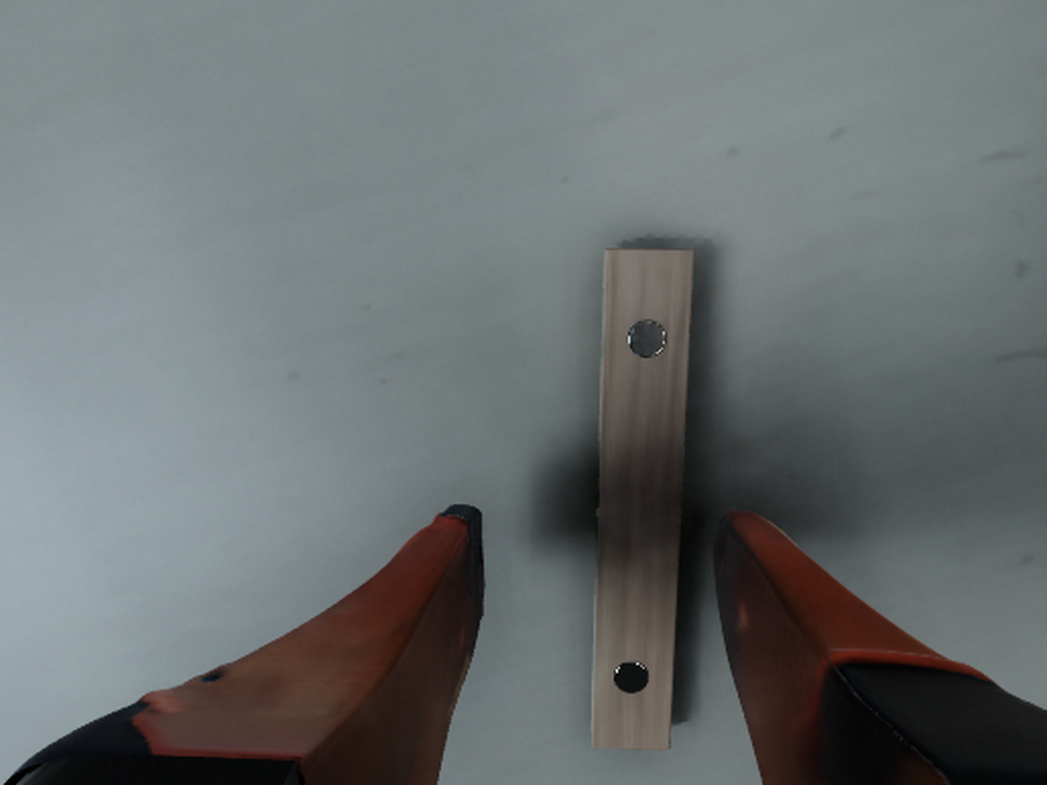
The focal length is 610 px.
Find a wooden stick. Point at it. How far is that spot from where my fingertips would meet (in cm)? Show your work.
Where the fingertips would meet: at (609, 547), depth ≈ 11.8 cm
Wooden stick: at (649, 472), depth ≈ 12.5 cm
Ahead = object depth − fingertip depth = 12.5 − 11.8 = 0.7 cm
Right of the fingertips ≈ 0.9 cm
Down from the fingertips ≈ -1.3 cm
Straight-line distance = √(ahead² + right² + down²) = √(0.7² + 0.9² + (-1.3)²) = 1.7 cm
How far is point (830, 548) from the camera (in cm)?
13.6
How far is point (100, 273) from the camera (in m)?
0.12
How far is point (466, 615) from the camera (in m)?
0.10
